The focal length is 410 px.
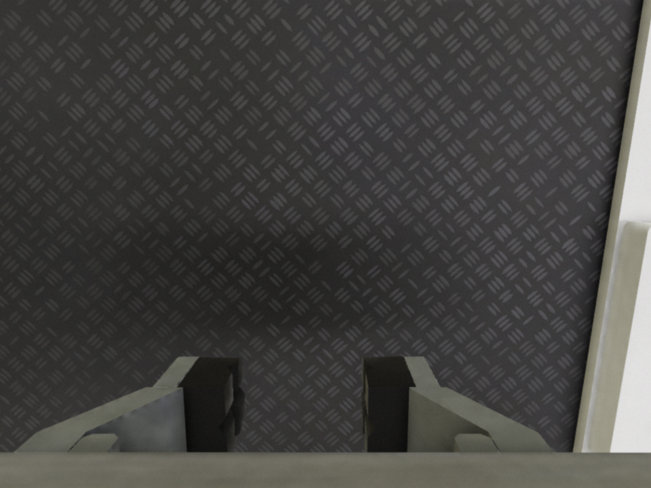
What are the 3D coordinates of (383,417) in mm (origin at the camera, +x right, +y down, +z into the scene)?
(12, 35, 83)

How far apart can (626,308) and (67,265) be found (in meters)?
0.24

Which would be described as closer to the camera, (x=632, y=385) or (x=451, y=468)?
(x=451, y=468)

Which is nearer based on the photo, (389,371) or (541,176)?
(389,371)

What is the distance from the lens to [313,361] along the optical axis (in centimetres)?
18.9

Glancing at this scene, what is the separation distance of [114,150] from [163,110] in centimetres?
2.7

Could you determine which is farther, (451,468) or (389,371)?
(389,371)

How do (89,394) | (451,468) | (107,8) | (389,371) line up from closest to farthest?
(451,468) → (389,371) → (107,8) → (89,394)

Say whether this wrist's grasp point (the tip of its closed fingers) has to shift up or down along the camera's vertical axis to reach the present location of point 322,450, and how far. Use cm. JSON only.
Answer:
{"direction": "down", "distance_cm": 6.4}

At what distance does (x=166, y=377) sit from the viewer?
0.09 meters

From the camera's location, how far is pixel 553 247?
0.588 feet

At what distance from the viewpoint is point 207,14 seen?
166mm

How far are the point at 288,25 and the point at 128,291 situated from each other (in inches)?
5.21

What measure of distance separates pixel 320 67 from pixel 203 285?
105mm

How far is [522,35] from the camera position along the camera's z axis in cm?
16.6

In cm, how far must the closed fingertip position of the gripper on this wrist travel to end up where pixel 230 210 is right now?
9.7

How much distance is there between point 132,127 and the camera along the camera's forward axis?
0.17 m

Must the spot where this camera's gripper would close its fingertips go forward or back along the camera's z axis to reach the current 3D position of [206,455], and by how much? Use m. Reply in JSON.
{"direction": "back", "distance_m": 0.053}

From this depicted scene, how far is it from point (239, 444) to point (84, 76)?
0.18 metres

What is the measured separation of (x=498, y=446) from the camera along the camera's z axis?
6.1cm

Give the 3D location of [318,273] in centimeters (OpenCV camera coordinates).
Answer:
(-0.3, 1.3, 18.3)

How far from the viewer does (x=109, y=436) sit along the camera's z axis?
0.07 metres

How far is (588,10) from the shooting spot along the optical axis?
16.4 centimetres

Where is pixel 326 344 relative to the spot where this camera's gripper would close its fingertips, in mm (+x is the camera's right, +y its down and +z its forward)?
(6, 12, 85)

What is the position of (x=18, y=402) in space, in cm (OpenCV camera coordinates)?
(-14.3, 7.4, 19.4)

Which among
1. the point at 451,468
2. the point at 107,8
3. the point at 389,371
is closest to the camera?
the point at 451,468

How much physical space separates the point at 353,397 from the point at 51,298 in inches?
5.65
